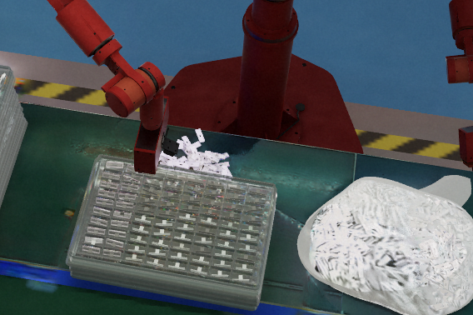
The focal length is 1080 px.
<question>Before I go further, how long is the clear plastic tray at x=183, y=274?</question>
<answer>Around 0.39 metres</answer>
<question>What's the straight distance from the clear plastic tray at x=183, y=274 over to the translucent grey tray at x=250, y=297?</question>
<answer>Around 0.14 metres</answer>
